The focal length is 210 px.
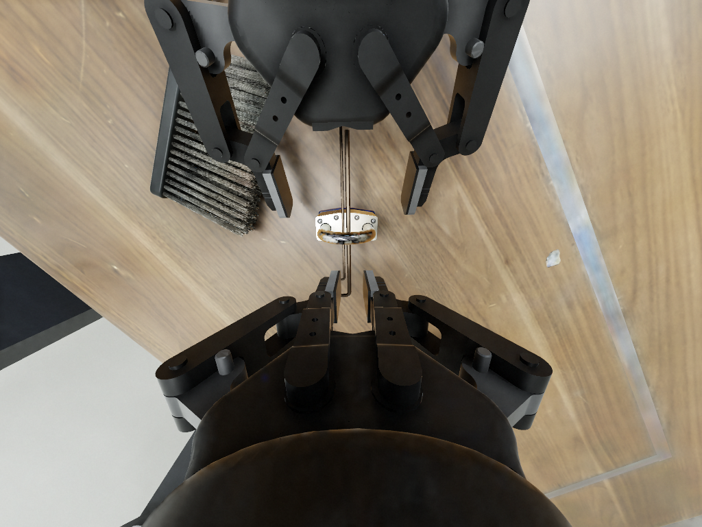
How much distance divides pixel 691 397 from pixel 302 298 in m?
0.534

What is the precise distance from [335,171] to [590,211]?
9.66 inches

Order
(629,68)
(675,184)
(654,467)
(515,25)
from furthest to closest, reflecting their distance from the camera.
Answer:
(654,467)
(675,184)
(629,68)
(515,25)

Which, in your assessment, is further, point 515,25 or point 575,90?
point 575,90

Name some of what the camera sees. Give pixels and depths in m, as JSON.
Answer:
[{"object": "hex key", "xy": [348, 205], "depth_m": 0.159}, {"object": "metal padlock", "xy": [328, 232], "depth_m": 0.136}]

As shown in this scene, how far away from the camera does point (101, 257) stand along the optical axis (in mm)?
214

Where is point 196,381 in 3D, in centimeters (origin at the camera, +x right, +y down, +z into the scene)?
(-5.2, 4.0, 7.0)

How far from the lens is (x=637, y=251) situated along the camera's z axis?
0.214 m

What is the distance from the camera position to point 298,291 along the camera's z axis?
22.7 cm

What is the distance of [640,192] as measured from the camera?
0.640ft

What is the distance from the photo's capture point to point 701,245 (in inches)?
8.35

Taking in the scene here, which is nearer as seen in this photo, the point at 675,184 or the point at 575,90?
the point at 575,90

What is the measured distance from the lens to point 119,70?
0.163m

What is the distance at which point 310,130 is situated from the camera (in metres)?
0.177

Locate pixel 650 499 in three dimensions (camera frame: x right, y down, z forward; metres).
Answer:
(0.519, 0.410, 0.364)

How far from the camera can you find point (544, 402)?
11.21 inches

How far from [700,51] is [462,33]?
0.804 ft

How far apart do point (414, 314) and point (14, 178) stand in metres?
0.359
